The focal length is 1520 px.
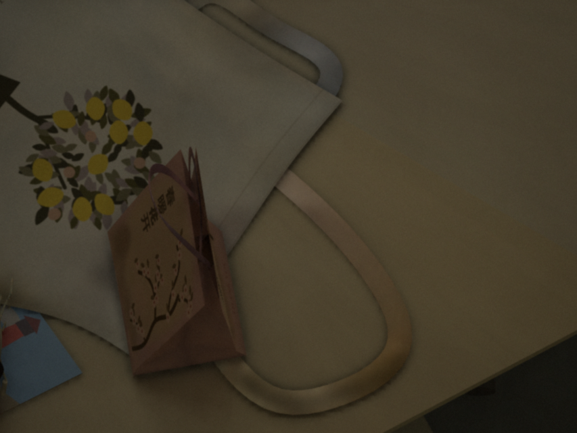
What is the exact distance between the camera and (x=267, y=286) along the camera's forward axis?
156.3 cm

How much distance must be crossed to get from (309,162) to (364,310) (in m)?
0.173

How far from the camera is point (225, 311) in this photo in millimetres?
1426

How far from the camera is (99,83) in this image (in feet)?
5.333

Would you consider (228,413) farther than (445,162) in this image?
No

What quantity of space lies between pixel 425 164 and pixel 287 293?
0.687 feet

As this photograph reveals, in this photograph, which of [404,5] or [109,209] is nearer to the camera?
[109,209]

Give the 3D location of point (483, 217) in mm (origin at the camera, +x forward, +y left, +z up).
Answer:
(1607, -206, -1)

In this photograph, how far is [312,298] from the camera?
61.47 inches

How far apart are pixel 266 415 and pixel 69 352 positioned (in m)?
0.207

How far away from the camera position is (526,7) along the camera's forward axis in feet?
5.586

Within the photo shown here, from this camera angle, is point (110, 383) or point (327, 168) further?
point (327, 168)

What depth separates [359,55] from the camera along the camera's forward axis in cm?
166.7

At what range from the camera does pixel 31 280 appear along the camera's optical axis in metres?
1.540

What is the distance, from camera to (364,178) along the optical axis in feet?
5.294

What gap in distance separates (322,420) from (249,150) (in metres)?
0.296

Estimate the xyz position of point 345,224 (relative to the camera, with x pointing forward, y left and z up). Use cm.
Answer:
(159.0, -6.0, -0.9)
